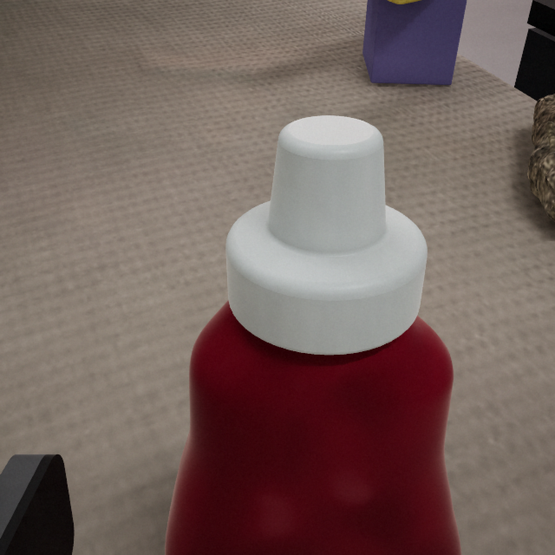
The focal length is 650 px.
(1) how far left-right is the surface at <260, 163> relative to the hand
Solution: left 19 millimeters
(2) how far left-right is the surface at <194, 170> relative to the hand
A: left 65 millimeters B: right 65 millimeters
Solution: A: left 65 millimeters
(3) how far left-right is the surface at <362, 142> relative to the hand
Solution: right 7 millimeters
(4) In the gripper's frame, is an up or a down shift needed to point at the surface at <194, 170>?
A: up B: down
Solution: B: down
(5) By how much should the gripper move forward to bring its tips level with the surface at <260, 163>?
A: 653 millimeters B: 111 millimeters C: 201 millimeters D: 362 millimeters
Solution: D: 362 millimeters
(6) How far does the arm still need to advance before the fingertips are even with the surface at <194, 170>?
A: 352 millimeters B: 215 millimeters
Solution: A: 352 millimeters
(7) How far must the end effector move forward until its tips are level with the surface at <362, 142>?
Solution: 17 millimeters
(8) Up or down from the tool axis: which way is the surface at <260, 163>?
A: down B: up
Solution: A: down
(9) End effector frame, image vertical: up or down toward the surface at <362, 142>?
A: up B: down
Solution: A: up
